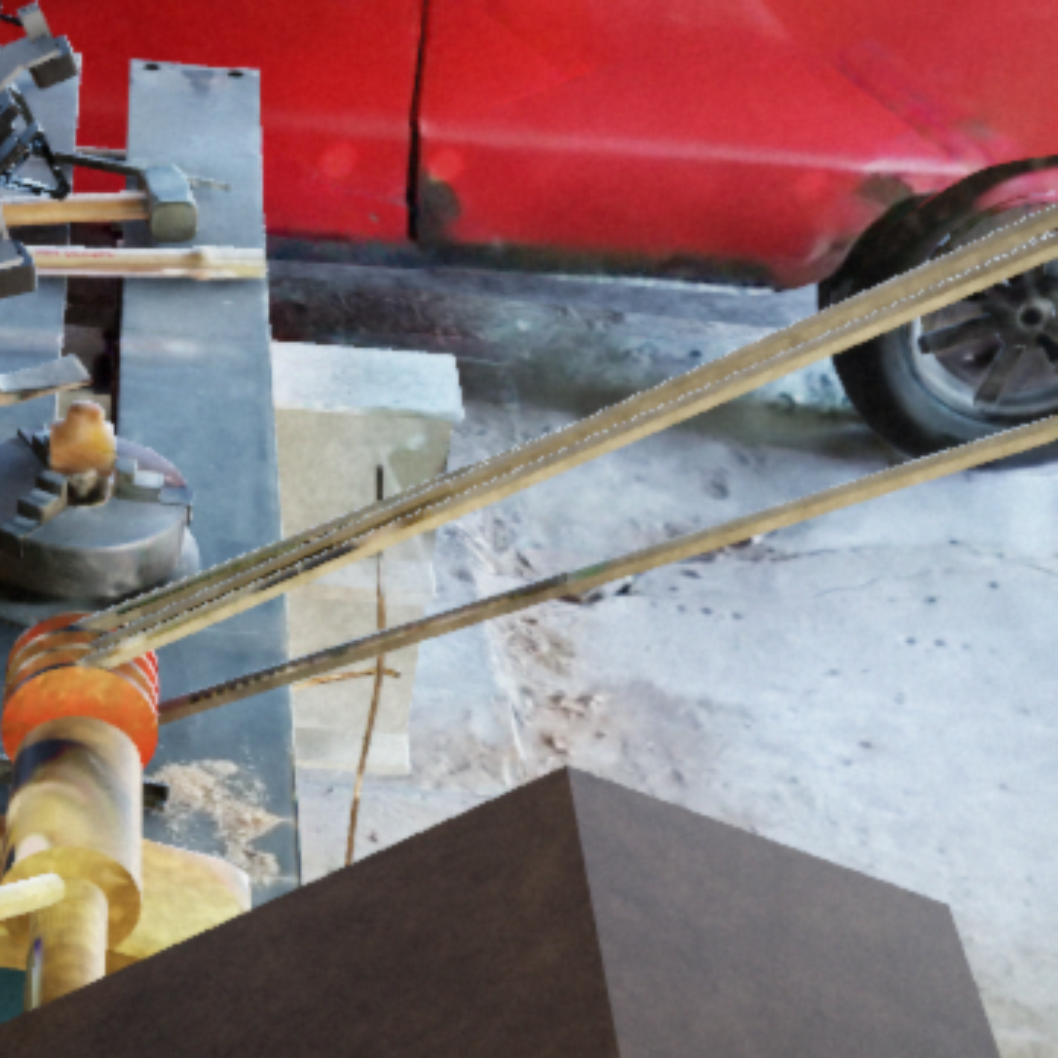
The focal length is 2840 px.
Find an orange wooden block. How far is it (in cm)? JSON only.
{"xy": [68, 439], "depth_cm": 223.4}
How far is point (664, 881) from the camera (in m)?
1.246
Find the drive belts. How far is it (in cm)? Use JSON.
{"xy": [194, 583], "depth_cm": 159.5}
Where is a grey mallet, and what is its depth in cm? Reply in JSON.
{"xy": [176, 206], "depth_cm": 281.5}
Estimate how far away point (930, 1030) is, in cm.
124.6
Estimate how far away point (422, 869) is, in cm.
128.5
